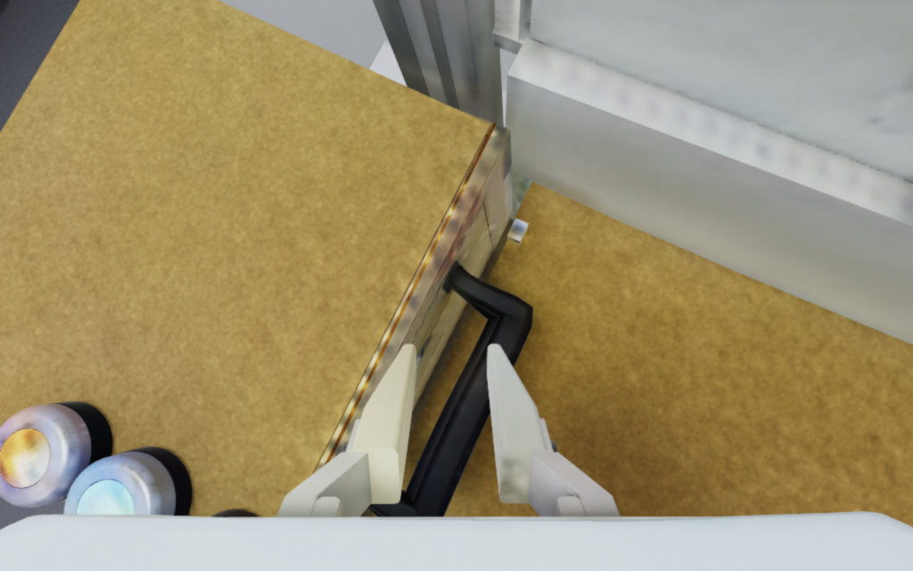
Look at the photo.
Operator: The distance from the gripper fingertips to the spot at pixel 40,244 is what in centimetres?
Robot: 42.1
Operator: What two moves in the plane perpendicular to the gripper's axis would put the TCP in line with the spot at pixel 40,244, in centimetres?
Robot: 35.6 left / 1.9 down
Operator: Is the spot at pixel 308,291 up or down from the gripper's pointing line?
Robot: down
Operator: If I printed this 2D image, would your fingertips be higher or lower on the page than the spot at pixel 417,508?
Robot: Higher.
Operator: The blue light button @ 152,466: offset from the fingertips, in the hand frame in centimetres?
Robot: 21.2 left / 14.2 down / 9.3 forward
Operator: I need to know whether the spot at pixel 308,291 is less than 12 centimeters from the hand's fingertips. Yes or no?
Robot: No.
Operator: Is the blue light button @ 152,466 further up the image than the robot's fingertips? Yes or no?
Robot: No.
